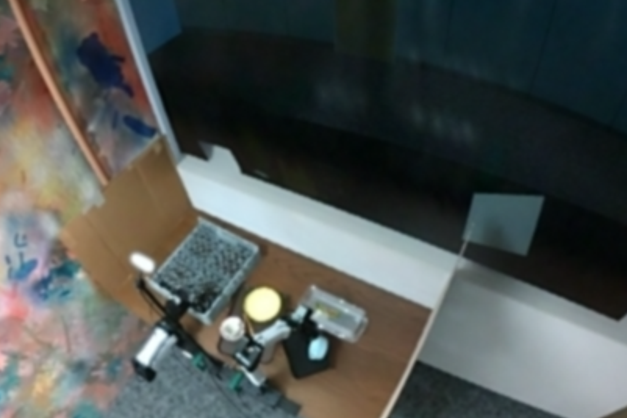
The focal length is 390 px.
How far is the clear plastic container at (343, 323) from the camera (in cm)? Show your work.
Physical span ≈ 32.2 cm
Edges: (301, 296), (359, 325)
Span in the image = √((359 − 301)² + (325 − 296)²) = 65 px
Distance = focal length × physical span / span in the image = 390 × 32.2 / 65 = 193.2 cm
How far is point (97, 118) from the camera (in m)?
1.566
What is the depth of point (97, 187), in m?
1.729
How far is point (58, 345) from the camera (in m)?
1.793
